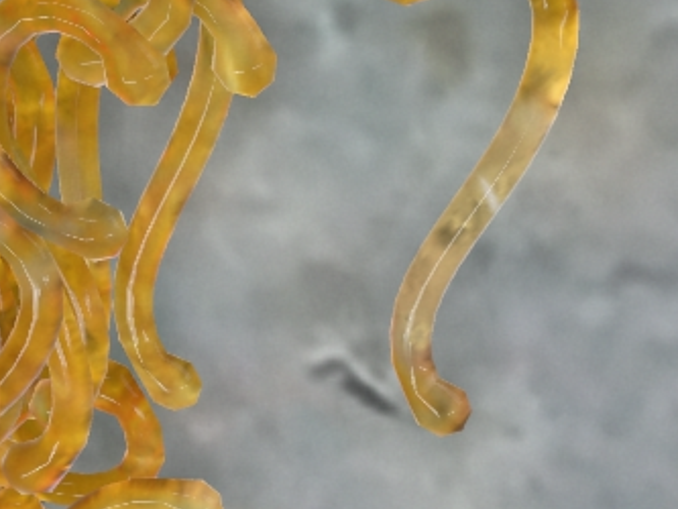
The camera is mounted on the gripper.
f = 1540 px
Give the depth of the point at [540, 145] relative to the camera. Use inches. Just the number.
7.1
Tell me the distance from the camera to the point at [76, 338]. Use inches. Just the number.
7.5
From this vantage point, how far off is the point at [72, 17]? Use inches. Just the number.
6.7
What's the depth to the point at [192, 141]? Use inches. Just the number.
7.4
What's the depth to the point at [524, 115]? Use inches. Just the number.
7.0
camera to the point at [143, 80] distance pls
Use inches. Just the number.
6.8
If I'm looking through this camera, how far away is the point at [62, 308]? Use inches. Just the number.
7.2
